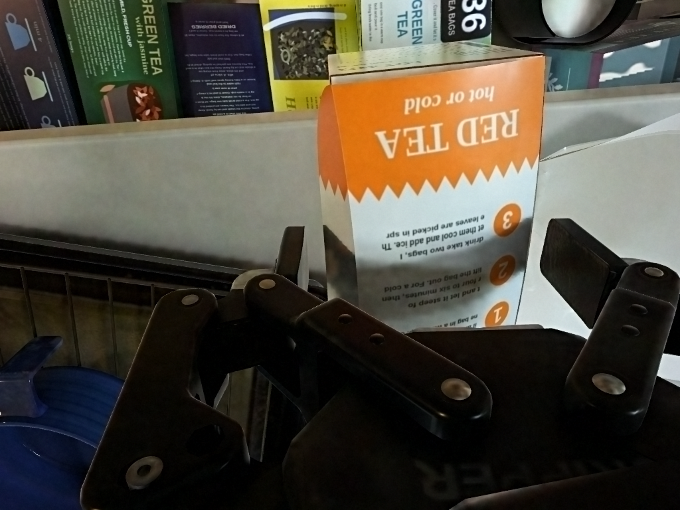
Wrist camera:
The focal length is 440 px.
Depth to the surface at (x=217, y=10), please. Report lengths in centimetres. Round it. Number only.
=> 32
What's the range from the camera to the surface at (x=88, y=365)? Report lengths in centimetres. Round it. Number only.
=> 29
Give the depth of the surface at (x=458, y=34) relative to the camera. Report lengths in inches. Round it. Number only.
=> 12
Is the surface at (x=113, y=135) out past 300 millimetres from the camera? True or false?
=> False.
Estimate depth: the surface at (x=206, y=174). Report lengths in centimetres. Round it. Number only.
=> 24
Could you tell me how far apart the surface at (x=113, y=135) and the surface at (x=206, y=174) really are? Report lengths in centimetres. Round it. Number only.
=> 5
